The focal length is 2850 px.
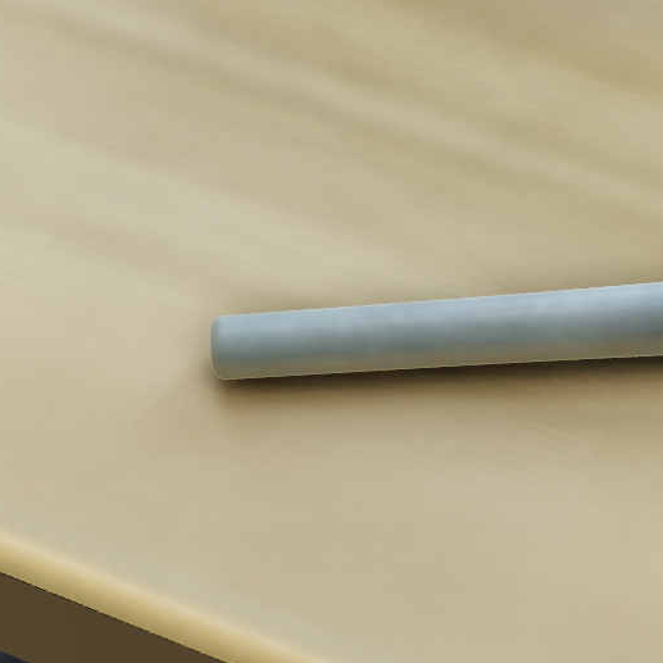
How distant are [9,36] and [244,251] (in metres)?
0.062

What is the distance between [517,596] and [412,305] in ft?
0.160

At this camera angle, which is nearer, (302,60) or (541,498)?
(541,498)

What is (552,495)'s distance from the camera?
1.384 ft

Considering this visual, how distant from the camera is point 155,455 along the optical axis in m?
0.428

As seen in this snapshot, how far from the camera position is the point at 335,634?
409mm

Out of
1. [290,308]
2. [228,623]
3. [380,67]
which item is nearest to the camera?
[228,623]

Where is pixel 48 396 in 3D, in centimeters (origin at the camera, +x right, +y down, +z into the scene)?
(-4.3, 1.0, 43.6)

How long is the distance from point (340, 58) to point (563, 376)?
75 millimetres

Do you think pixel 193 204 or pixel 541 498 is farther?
pixel 193 204

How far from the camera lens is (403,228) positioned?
0.454 m

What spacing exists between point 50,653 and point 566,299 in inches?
3.73

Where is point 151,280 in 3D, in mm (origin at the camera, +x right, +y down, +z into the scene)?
(-28, -8, 449)

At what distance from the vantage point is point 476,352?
1.410ft

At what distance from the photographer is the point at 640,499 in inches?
16.57

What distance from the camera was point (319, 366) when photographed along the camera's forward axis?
431 millimetres

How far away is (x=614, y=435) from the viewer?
0.428 m
